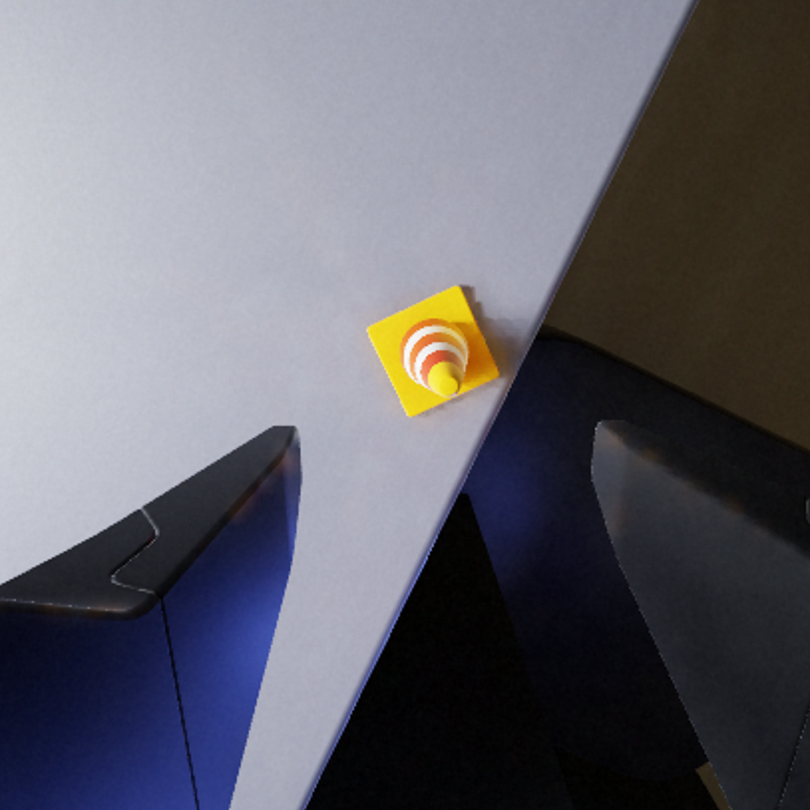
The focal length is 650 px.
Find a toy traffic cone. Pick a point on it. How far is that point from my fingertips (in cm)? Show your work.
Where the fingertips would meet: at (447, 455), depth ~ 10.7 cm
Toy traffic cone: at (456, 357), depth ~ 15.1 cm
Ahead = object depth - fingertip depth = 15.1 - 10.7 = 4.4 cm
Right of the fingertips ~ 0.6 cm
Down from the fingertips ~ -1.7 cm
Straight-line distance = sqrt(ahead**2 + right**2 + down**2) = sqrt(4.4**2 + 0.6**2 + (-1.7)**2) = 4.8 cm
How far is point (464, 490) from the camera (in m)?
0.742
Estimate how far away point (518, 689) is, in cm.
41.6
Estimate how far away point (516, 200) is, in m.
0.174
